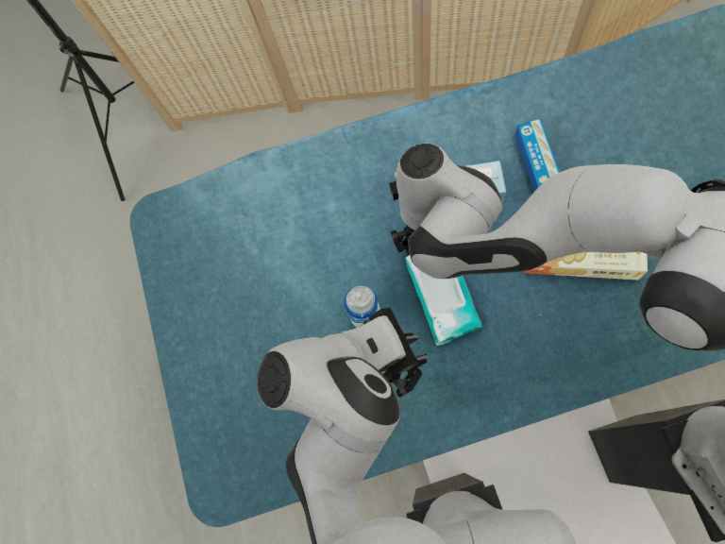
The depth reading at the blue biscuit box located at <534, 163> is 1.25 metres.
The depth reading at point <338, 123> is 2.22 metres.
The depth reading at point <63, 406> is 2.02 metres.
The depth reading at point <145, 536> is 1.87 metres.
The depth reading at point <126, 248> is 2.16 metres.
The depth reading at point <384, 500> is 1.83 metres.
